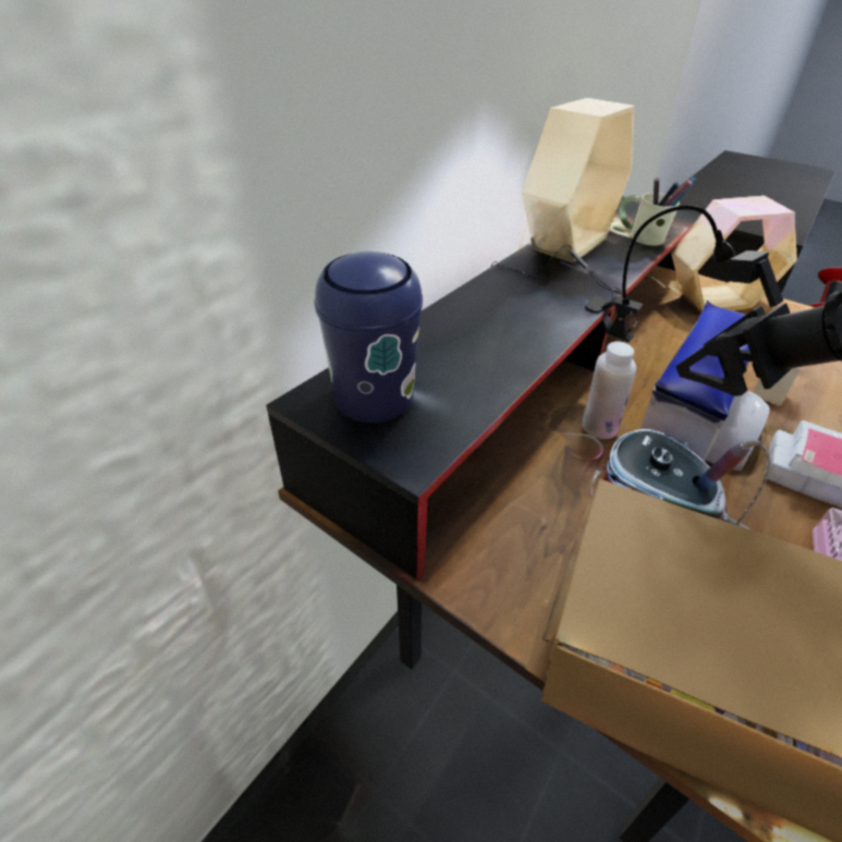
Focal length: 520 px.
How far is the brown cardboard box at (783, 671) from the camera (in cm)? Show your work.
True size: about 25.5 cm
Edges: (727, 791), (837, 559)
Apparent size = sqrt((837 - 727)^2 + (791 - 559)^2) = 257 px
Depth = focal length * true size / apparent size = 520 * 25.5 / 257 = 51.6 cm
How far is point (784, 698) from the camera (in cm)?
45.7
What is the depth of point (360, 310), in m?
0.540
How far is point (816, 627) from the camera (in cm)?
50.7
